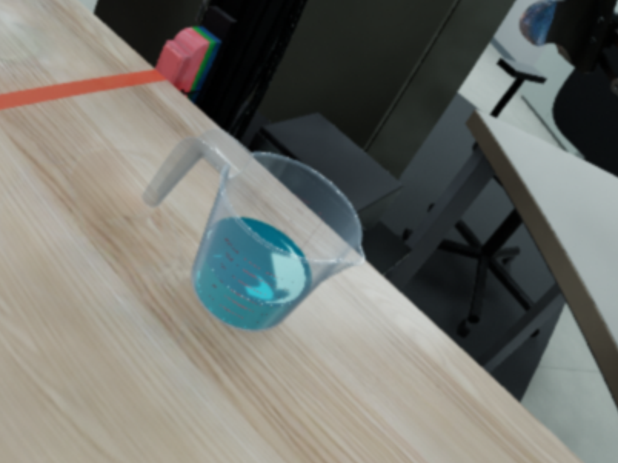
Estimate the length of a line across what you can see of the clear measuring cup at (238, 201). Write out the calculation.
Physical size ~ 12.2 cm
Edges: (192, 137), (307, 297)
Size in the image = sqrt((307 - 192)**2 + (297 - 137)**2) = 197 px
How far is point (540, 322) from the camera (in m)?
1.34
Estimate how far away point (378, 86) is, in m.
1.08
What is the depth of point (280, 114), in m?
1.25
